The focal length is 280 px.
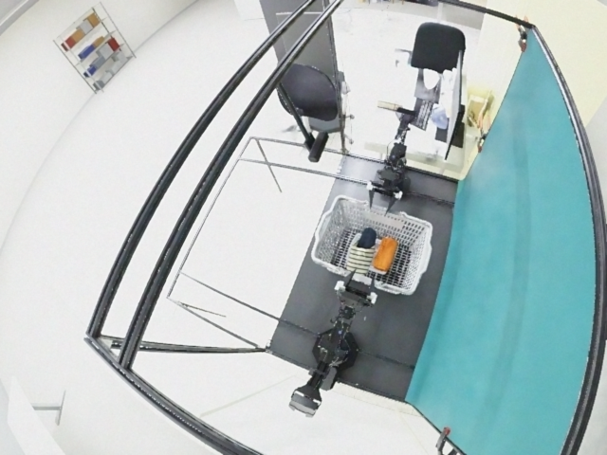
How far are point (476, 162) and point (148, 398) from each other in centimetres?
148.3

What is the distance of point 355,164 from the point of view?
62.70 inches

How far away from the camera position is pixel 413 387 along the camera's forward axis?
100.8 cm

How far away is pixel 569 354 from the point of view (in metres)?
0.25

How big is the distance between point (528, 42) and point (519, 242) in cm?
67.0

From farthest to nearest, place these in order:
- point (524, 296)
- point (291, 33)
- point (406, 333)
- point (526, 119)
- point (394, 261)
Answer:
1. point (291, 33)
2. point (394, 261)
3. point (406, 333)
4. point (526, 119)
5. point (524, 296)

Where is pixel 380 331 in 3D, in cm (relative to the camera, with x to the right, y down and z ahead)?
(36.1, 48.4, 119.5)

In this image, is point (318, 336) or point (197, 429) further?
point (318, 336)

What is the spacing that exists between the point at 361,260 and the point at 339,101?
0.77 metres

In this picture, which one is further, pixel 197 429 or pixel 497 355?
pixel 497 355

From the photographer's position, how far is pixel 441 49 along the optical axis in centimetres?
165.3

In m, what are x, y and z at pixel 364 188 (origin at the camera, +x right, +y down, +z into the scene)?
(0.343, -0.221, 1.516)

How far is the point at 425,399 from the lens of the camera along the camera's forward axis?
0.83 metres

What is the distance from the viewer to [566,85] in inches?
14.91

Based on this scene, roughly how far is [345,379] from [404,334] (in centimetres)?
34.5

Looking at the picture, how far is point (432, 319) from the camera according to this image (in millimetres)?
1148

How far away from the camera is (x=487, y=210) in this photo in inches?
33.85
